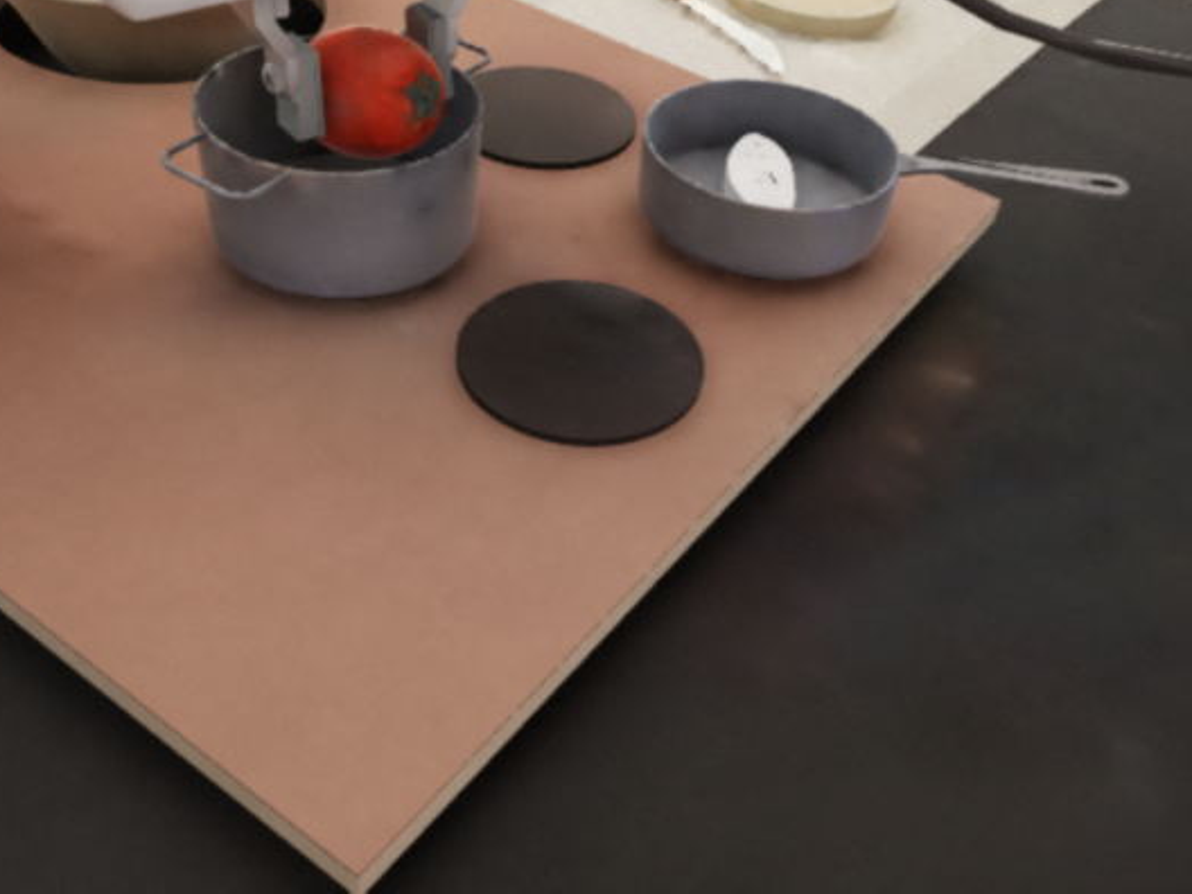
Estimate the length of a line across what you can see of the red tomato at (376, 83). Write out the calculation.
Real size ≈ 5.0 cm
Opposite edges: (373, 27), (382, 157)
Size in pixels = √((382 − 373)² + (157 − 27)²) = 130 px
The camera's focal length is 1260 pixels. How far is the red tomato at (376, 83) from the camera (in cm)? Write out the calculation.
Distance = focal length × real size ÷ size in pixels = 1260 × 5.0 ÷ 130 = 48.5 cm
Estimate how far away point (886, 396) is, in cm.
57.8
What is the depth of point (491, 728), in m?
0.376
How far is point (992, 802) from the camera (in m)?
0.424
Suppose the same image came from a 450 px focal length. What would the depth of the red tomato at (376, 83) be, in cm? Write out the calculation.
Distance = focal length × real size ÷ size in pixels = 450 × 5.0 ÷ 130 = 17.3 cm
